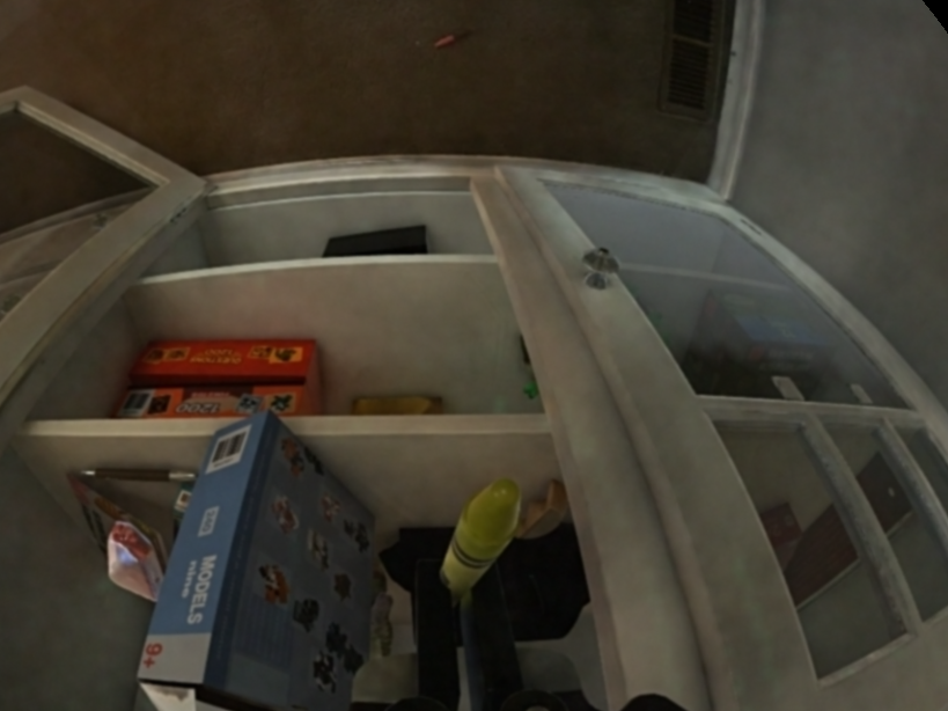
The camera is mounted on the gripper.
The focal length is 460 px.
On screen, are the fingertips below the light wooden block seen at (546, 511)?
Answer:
Yes.
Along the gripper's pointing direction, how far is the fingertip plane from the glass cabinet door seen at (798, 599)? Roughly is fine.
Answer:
0.04m.
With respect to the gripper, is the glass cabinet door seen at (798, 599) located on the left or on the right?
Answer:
Right.
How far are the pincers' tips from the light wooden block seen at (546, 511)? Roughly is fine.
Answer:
0.28m.
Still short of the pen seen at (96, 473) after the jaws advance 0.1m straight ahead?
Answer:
Yes.
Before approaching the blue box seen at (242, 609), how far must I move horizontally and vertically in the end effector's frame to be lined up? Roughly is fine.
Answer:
0.10m left, 0.11m down.
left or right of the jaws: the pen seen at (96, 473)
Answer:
Left.
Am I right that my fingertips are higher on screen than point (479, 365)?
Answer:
No.
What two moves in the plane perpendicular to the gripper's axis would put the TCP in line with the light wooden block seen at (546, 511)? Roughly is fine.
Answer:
0.10m right, 0.14m down.
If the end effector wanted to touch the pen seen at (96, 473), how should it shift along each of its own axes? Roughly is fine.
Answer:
0.31m left, 0.12m down, 0.23m forward.
